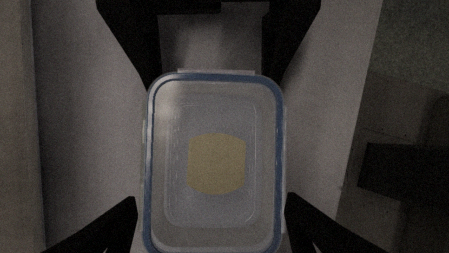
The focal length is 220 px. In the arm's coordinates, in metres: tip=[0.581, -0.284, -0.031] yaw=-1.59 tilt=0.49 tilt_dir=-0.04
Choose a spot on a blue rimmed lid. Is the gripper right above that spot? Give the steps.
Blue rimmed lid: pixel (189, 112)
Spot straight below the gripper: (211, 190)
Error right in the picture ~ -0.015 m
Error up in the picture ~ 0.049 m
Picture right, in the arm's axes = (cos(yaw), sin(yaw)) = (cos(-1.59), sin(-1.59)) = (-0.019, -1.000)
Picture up, in the arm's axes = (-sin(yaw), cos(yaw)) = (1.000, -0.019)
Move = error right * picture right + error up * picture up = -0.015 * (-0.019, -1.000) + 0.049 * (1.000, -0.019) = (0.049, 0.014) m
Goal = tip + move = (0.581, -0.284) + (0.049, 0.014) = (0.630, -0.270) m
Distance to move = sqrt(0.049**2 + 0.014**2) = 0.051 m
Lined up (within 0.02 m)? 0.051 >= 0.02, so no
